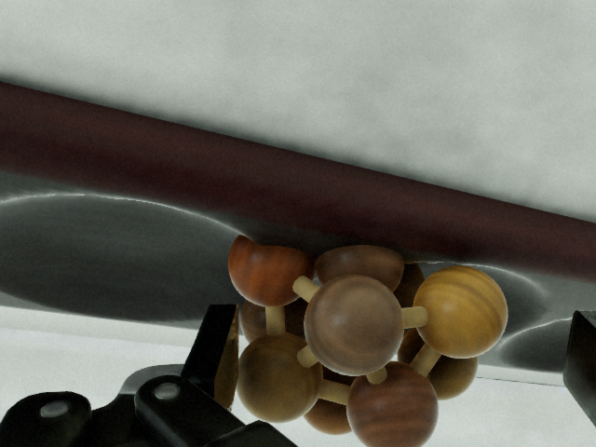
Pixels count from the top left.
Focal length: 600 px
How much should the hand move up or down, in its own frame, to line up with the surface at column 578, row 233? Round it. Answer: For the arm to point straight at the surface at column 578, row 233, its up/down shift in the end effector's frame is 2 cm up.
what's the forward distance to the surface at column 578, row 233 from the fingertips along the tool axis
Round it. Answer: Around 1 cm forward.
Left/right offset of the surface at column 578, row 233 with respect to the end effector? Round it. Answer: Looks like 5 cm to the right.
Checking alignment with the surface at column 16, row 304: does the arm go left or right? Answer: Left, that's it.
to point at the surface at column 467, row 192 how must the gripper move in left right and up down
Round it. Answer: The offset is 2 cm to the right and 3 cm up.
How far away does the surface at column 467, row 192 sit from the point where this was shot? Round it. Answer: 16 cm from the camera.
